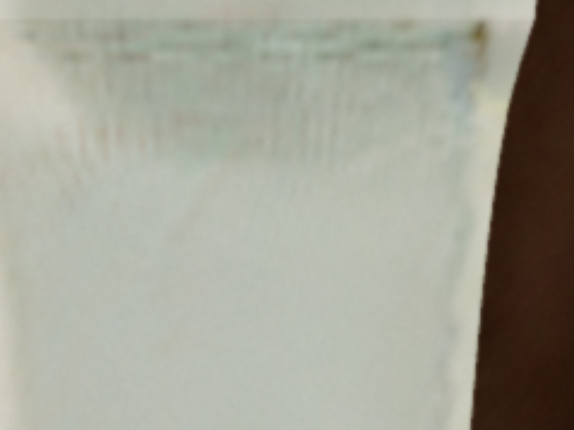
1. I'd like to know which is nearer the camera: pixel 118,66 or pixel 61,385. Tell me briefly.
pixel 118,66
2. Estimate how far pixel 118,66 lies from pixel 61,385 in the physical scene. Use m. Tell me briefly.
About 0.038 m, straight-line.
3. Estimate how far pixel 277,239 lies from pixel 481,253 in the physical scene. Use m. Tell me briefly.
Straight line: 0.021 m.
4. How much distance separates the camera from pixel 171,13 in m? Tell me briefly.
Somewhere near 0.119 m.
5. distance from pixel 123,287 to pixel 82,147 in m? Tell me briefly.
I'd say 0.016 m.
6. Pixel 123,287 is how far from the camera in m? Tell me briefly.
Roughly 0.140 m from the viewpoint.
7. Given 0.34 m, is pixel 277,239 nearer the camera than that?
yes
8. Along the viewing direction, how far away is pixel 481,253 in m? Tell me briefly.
Depth: 0.141 m.
